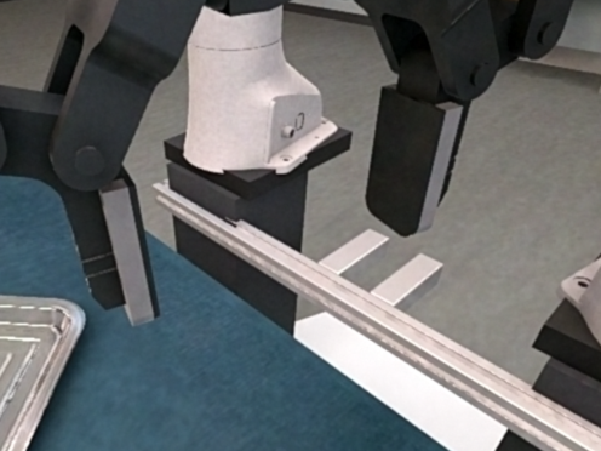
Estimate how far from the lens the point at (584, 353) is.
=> The depth is 15.8in.
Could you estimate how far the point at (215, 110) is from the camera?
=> Close to 22.9in.
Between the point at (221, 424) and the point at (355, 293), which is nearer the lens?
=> The point at (221, 424) is closer to the camera.
